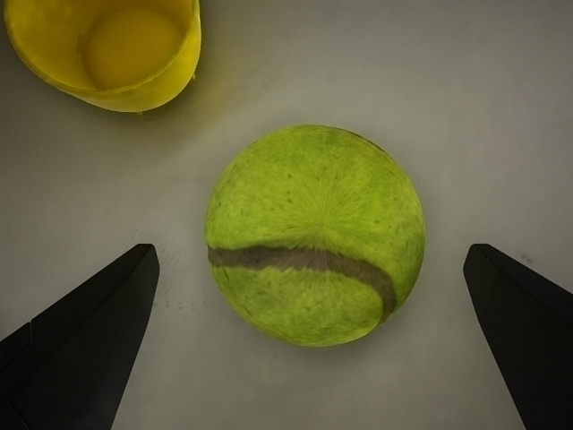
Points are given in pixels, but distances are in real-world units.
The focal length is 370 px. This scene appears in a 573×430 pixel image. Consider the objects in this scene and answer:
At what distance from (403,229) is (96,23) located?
14.0cm

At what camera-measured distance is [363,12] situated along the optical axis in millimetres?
153

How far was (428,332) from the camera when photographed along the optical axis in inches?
5.50

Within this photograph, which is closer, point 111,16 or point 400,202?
point 400,202

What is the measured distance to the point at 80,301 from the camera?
77 mm

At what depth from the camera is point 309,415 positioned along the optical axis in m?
0.14

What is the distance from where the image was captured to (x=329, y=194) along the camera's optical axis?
82mm

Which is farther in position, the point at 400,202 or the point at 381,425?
the point at 381,425

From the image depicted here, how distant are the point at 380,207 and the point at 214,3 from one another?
121 millimetres

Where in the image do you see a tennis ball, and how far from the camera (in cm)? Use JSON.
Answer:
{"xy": [339, 244], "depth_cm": 8.0}

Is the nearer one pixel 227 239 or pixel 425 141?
pixel 227 239

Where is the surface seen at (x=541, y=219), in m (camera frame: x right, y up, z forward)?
(0.098, -0.002, 0.144)

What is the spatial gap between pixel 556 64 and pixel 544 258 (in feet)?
0.26

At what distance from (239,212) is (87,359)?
42 mm

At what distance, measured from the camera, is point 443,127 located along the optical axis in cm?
14.8

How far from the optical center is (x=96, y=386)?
0.08 metres

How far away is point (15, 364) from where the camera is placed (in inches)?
2.42

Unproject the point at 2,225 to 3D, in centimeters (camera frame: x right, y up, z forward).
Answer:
(-11.0, -0.4, 14.4)
